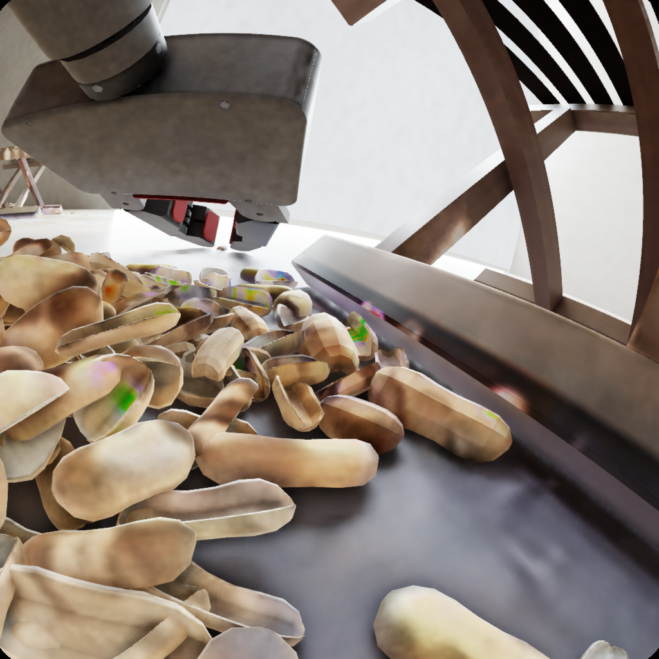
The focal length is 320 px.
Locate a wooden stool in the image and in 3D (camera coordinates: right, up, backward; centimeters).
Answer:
[555, 371], at (6.7, -1.2, -7.7)

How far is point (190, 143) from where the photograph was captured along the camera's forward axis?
125 mm

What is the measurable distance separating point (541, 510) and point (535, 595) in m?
0.028

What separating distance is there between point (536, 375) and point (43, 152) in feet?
0.855

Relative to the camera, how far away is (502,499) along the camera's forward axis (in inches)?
2.56

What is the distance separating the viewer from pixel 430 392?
0.091m

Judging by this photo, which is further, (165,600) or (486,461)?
(486,461)

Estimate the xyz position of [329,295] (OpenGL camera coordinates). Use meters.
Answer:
(0.000, 0.022, -0.207)

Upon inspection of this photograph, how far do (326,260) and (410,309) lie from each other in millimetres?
93

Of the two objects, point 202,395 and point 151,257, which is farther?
point 151,257

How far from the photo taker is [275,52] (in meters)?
0.094

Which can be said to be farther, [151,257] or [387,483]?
[151,257]

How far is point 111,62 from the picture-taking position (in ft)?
0.214

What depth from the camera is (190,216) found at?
31.9 centimetres

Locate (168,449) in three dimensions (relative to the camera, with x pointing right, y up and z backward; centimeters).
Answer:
(-2.5, -1.8, -4.2)

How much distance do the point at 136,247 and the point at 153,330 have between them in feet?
1.077

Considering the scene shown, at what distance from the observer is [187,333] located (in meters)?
0.101

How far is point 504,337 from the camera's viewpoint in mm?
95
